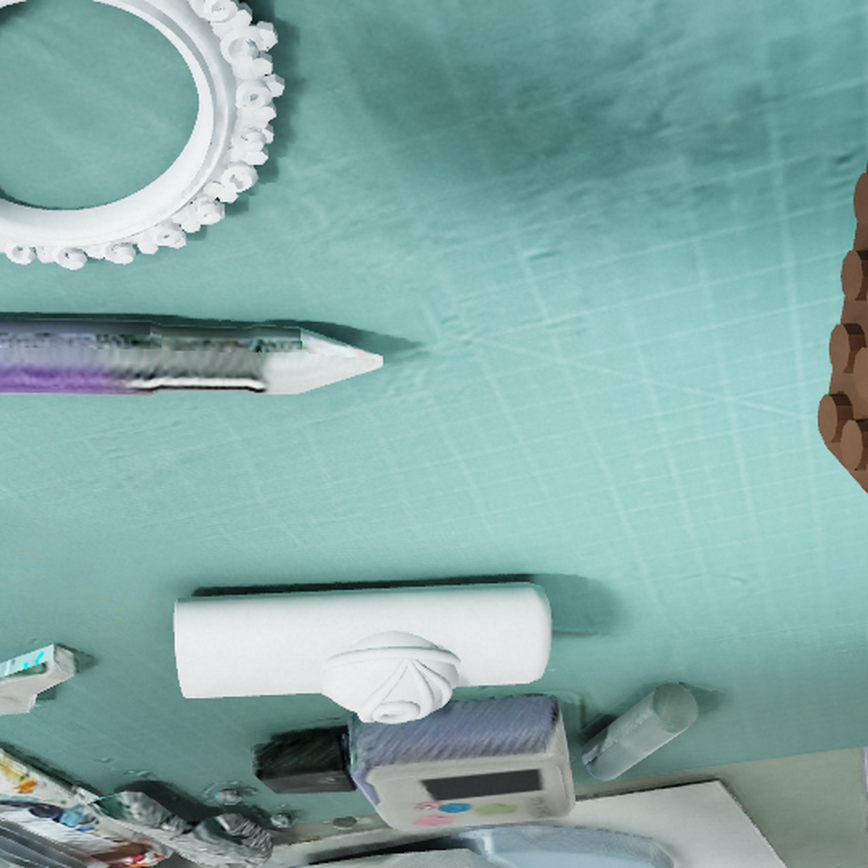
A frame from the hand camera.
(1) The spot at pixel (x=653, y=432) — how much sideways and how much up or down to line up, in centimetres?
Solution: 6.0 centimeters right, 5.6 centimeters down.
(2) In the direction the fingers point, how far is the spot at pixel (x=535, y=96) ahead of the jaws, in centimetres?
Solution: 4.8 centimeters.
(3) If I want the fingers aimed exactly at the spot at pixel (x=535, y=96), how do I shift them without going forward, in centimetres?
Solution: 3.1 centimeters right, 0.1 centimeters up.
(4) From the tips of the fingers, how far forward along the approach axis is the spot at pixel (x=653, y=432), in centimetres?
Solution: 8.8 centimeters.
(5) What's the distance from my viewpoint to the spot at pixel (x=682, y=164), in centimetres?
Solution: 15.2 centimeters.
(6) Please report the left/right offset of the spot at pixel (x=682, y=164) from the gripper. (in centimetres)
Solution: 4.9 centimeters right.
